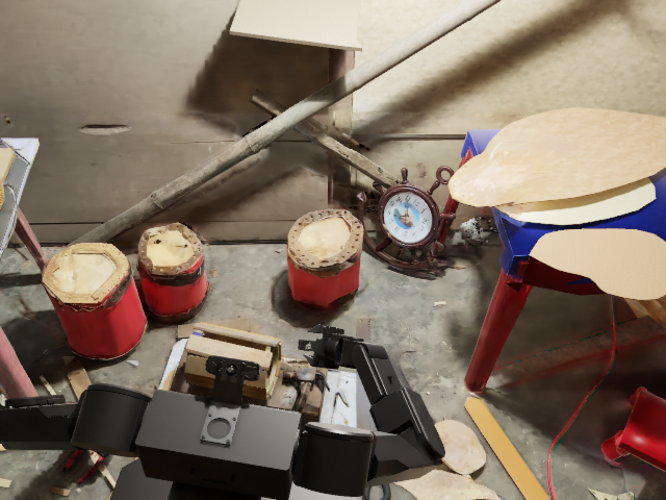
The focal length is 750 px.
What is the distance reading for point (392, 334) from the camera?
2.351m

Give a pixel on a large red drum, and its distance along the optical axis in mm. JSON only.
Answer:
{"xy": [107, 326], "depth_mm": 2099}

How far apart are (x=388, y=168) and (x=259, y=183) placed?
1.443ft

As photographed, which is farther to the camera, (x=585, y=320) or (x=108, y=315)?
(x=585, y=320)

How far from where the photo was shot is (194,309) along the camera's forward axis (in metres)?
2.321

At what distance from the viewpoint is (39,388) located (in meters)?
2.159

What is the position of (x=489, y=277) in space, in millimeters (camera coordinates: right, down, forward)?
(532, 94, 2536)

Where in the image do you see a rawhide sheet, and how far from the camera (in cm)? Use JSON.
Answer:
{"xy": [633, 258], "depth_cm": 185.7}

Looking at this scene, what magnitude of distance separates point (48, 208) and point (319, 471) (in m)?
1.596

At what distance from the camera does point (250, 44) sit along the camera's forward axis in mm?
2223

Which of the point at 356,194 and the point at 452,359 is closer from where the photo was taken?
the point at 452,359

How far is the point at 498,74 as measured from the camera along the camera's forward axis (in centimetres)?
238.6

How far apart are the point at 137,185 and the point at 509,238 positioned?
4.013 ft

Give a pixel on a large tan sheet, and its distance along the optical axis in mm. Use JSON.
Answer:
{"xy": [580, 145], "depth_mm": 2142}

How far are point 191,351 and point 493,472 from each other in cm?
88.6

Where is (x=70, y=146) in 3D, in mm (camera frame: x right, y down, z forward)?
(-825, -325, 2343)

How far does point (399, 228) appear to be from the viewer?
247.7cm

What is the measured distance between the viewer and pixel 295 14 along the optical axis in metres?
2.104

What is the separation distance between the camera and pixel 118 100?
227.9 centimetres
